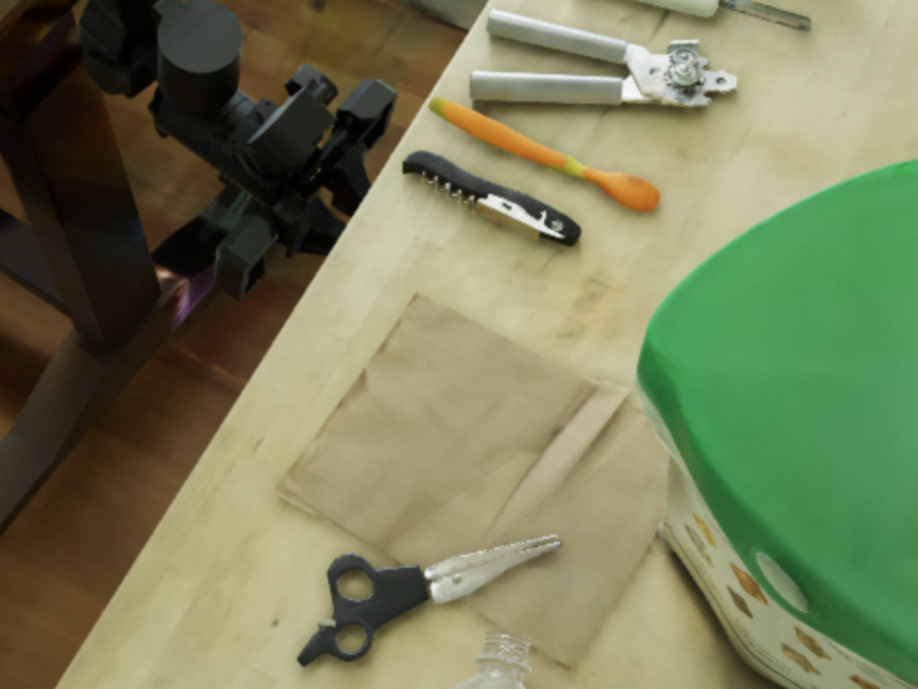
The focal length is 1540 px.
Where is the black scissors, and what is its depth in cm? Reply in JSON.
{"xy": [396, 586], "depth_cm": 91.1}
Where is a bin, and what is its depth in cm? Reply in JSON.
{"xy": [908, 572], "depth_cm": 67.6}
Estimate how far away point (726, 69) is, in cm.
106.4
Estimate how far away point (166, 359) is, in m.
2.007
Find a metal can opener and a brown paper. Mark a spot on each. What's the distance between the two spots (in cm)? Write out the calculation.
Metal can opener: at (683, 67), depth ≈ 103.7 cm
Brown paper: at (472, 446), depth ≈ 95.0 cm
Gap across the image ≈ 29.6 cm
Depth gap = 103.7 - 95.0 = 8.7 cm
Distance = √(gap across the image² + depth gap²) = √(29.6² + 8.7²) = 30.9 cm
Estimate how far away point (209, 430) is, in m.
1.962
